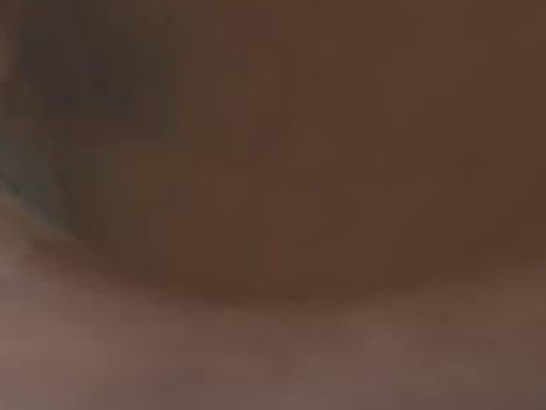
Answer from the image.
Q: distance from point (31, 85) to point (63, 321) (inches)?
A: About 3.6 in.
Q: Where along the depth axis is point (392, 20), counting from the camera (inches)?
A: About 7.3 in.
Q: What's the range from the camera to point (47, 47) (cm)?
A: About 18.0 cm.
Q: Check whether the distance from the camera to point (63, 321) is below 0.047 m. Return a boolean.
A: False
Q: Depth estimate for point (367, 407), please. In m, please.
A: About 0.089 m.
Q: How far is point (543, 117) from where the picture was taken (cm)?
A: About 17.1 cm.
